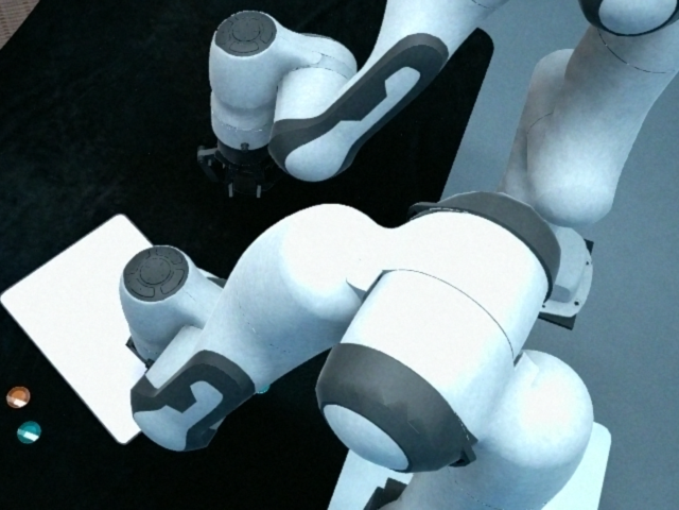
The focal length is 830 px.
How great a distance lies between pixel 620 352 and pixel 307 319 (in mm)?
1700

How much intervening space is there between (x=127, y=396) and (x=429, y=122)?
70.3 cm

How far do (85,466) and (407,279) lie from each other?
2.500 ft

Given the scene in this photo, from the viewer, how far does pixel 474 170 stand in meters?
2.342

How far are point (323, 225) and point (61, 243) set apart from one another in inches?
32.29

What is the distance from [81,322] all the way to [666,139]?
1888mm

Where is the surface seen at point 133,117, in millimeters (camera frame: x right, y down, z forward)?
(-354, -236, 1426)

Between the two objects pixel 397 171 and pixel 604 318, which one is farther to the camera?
pixel 604 318

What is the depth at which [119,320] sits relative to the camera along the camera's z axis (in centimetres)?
124.7

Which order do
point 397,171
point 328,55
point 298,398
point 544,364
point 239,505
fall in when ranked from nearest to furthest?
point 544,364 → point 328,55 → point 239,505 → point 298,398 → point 397,171

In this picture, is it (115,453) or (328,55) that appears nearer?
(328,55)

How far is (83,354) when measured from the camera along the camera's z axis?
1217mm

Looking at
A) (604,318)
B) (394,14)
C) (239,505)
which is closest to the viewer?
(394,14)

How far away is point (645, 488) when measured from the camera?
1958 millimetres

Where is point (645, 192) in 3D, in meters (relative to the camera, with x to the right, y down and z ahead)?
(0.879, -0.178, 2.366)

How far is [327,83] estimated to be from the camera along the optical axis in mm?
964

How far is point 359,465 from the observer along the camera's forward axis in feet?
5.727

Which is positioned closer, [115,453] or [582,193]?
[582,193]

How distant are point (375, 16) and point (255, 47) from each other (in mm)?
714

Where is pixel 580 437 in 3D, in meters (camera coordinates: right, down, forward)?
(0.170, 0.128, 0.581)

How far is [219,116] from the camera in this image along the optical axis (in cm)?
103.9

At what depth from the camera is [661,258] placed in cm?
226.6

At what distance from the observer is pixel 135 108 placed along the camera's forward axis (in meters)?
1.435
